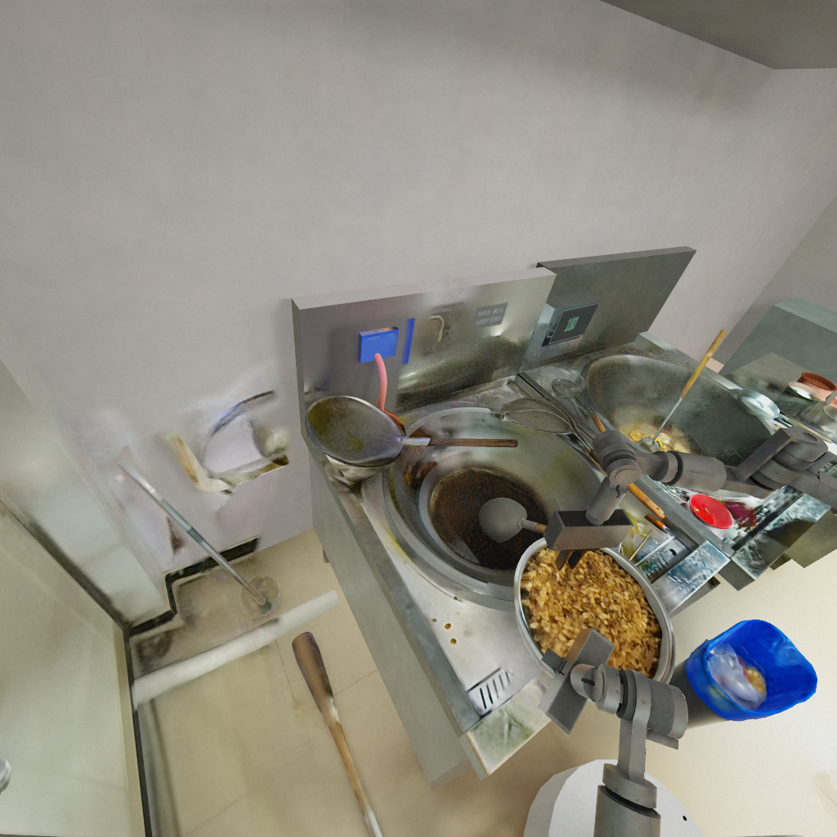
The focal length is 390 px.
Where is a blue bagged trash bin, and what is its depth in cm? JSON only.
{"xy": [749, 663], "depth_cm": 146.5}
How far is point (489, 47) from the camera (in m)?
1.009
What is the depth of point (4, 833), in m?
0.593
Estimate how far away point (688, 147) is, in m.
1.705
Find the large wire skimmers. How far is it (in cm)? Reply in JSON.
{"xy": [561, 422], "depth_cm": 149.5}
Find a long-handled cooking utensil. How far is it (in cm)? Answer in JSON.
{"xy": [364, 427], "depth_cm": 131.1}
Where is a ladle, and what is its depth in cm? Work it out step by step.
Position in the image: (503, 520)
Opposite edges: (507, 497), (515, 534)
Size in the image = sqrt((515 - 507)^2 + (534 - 497)^2) = 38 px
Real size: about 14.2 cm
Depth = focal length * real size / size in the image = 390 * 14.2 / 38 = 145.7 cm
